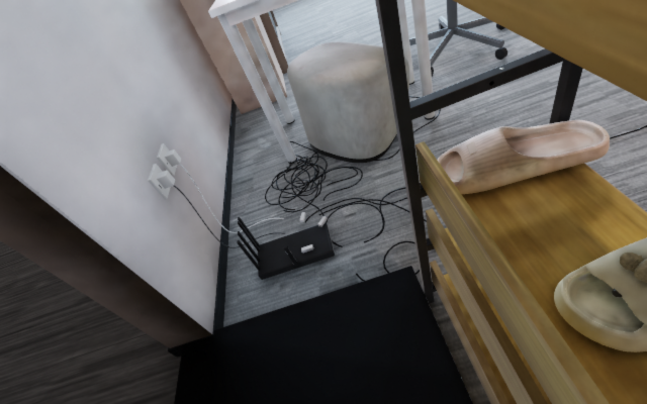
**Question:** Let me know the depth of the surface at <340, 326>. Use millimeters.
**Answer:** 953

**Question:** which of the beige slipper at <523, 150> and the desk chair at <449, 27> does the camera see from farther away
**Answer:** desk chair

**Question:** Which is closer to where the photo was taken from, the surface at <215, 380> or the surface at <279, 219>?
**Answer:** surface at <215, 380>

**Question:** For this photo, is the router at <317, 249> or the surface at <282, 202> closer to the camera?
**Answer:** router at <317, 249>

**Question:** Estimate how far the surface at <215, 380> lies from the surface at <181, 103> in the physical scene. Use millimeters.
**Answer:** 1094

